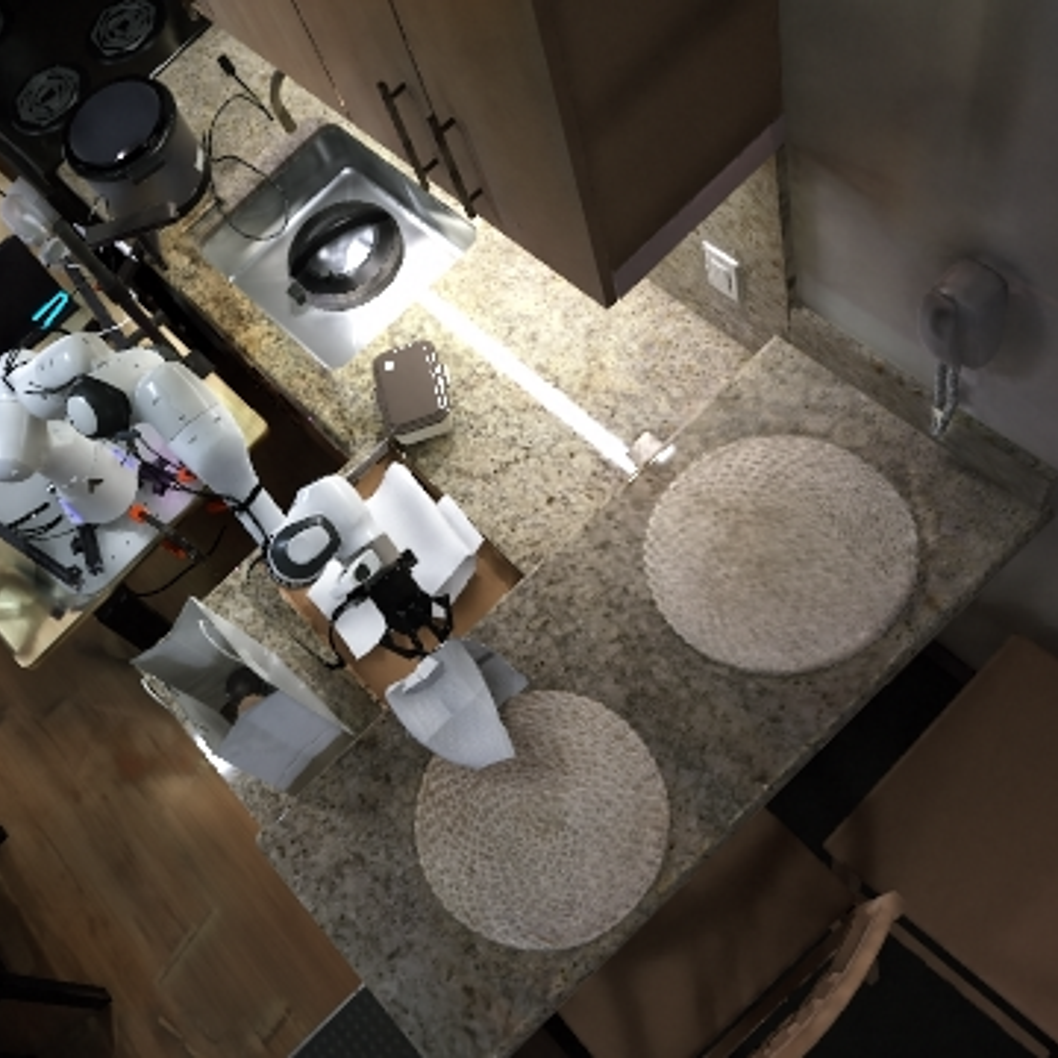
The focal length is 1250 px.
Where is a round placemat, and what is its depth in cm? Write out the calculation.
Pixel: (568, 877)
Edge pixels: (444, 902), (648, 746)
Span in the image = sqrt((648 - 444)^2 + (902 - 746)^2) = 257 px
Actual span ≈ 37.9 cm
Depth = focal length * actual span / span in the image = 1250 * 37.9 / 257 = 184.3 cm
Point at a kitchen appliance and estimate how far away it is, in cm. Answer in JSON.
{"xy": [168, 166], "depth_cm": 261.2}
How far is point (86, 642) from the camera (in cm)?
341.8
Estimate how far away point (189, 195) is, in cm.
269.6
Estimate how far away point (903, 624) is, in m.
1.792
